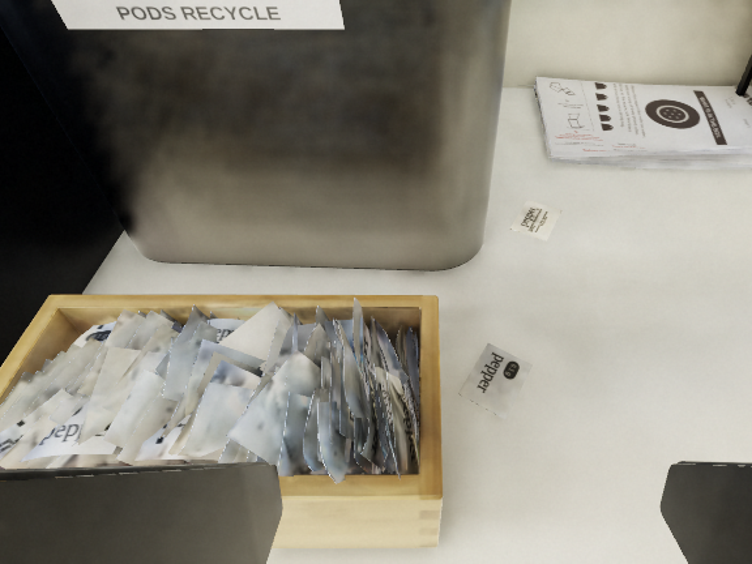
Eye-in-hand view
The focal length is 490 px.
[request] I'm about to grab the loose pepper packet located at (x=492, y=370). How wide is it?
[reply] 2.7 cm
